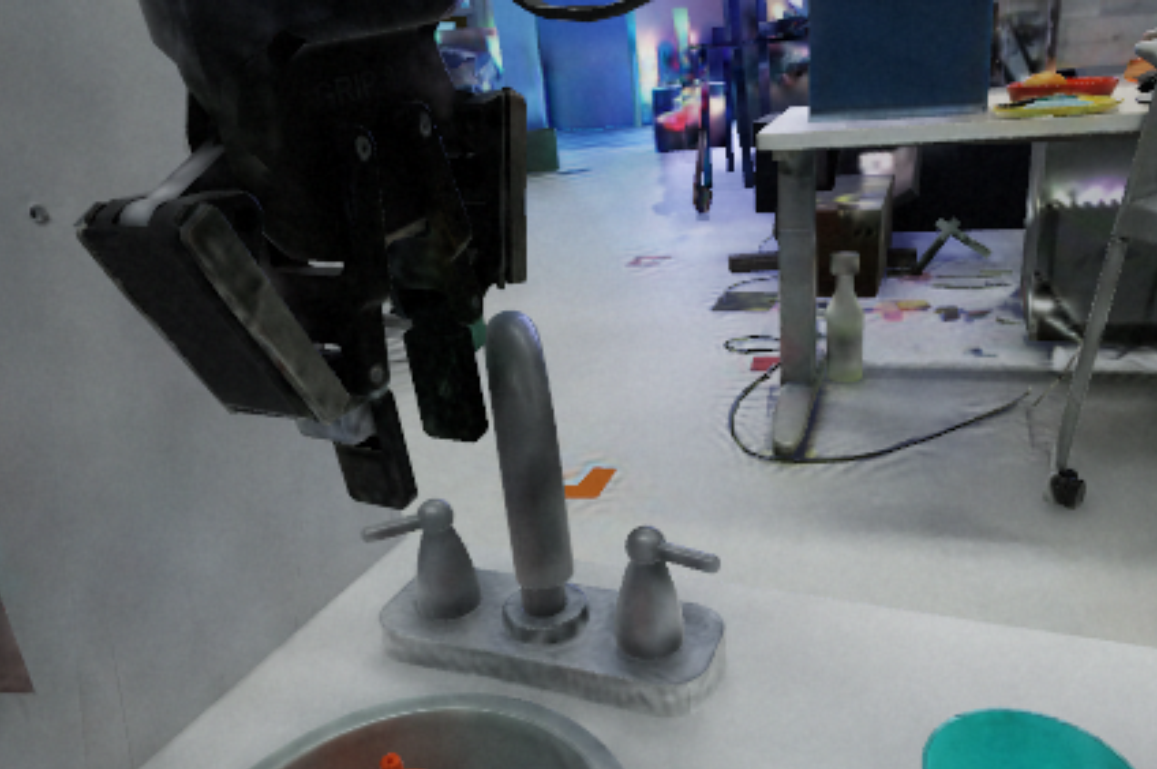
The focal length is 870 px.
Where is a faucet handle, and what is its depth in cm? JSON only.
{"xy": [648, 554], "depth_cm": 34.6}
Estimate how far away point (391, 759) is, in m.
0.269
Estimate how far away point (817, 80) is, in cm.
140.3
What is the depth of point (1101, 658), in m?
0.358
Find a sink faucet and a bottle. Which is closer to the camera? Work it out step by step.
Sink faucet: pixel (538, 473), depth ~ 26.6 cm
Bottle: pixel (844, 334), depth ~ 186.2 cm
Comparison: 26.6 < 186.2
Closer: sink faucet
